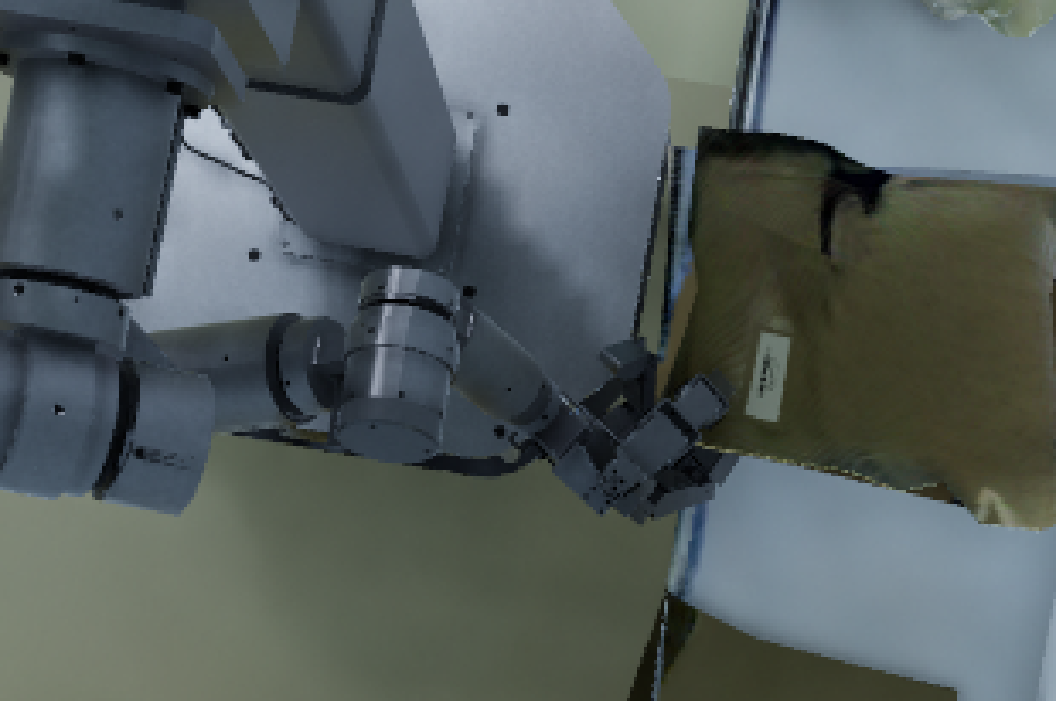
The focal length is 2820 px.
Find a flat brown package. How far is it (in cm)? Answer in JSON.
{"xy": [866, 369], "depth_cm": 195.7}
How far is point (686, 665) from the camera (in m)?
2.081
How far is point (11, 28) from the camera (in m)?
1.573
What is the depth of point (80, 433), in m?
1.555
